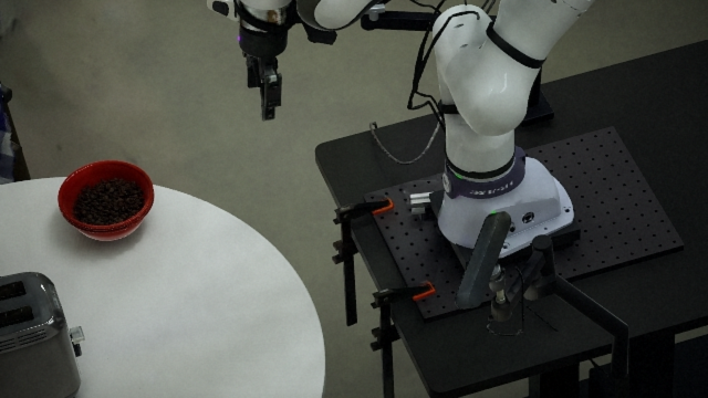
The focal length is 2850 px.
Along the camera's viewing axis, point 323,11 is fourteen feet out.
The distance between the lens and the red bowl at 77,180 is sixteen feet.
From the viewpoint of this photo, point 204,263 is sixteen feet away.
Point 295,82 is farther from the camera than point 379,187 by five feet.
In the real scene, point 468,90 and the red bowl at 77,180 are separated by three feet, point to point.
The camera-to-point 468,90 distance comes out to fourteen feet.
